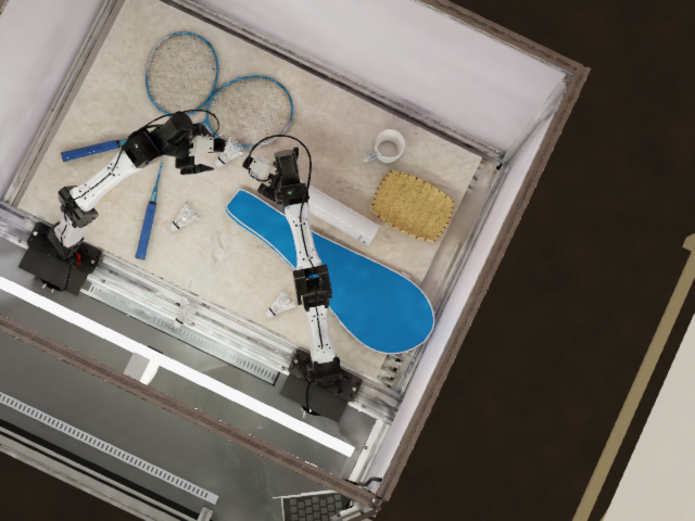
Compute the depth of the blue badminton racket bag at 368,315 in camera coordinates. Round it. 4.5 m, roughly.
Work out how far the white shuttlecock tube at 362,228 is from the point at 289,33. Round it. 0.6 m
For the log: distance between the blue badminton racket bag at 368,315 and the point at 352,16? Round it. roughly 0.9 m
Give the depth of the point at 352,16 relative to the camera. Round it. It's 4.1 m away.
